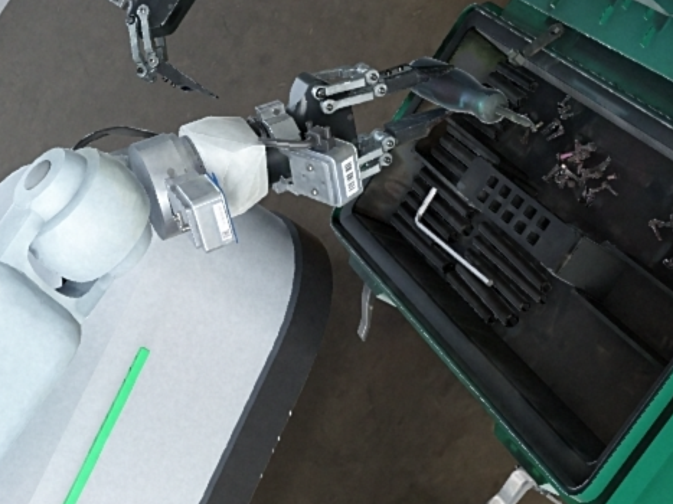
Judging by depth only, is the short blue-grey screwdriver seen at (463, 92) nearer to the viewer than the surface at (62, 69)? yes
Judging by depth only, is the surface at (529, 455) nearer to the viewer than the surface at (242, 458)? yes
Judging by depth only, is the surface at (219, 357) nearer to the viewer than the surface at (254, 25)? yes
